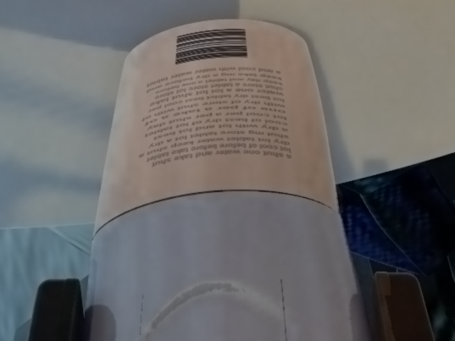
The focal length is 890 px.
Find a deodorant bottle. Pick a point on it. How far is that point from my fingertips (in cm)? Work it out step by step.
Where the fingertips would meet: at (228, 304), depth ≈ 15.1 cm
Deodorant bottle: at (230, 125), depth ≈ 17.3 cm
Ahead = object depth - fingertip depth = 17.3 - 15.1 = 2.2 cm
Right of the fingertips ≈ 0.0 cm
Down from the fingertips ≈ -3.2 cm
Total distance = √(ahead² + right² + down²) = √(2.2² + 0.0² + (-3.2)²) = 3.9 cm
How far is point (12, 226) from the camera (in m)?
0.29
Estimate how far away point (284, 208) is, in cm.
15.2
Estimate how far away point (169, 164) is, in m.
0.17
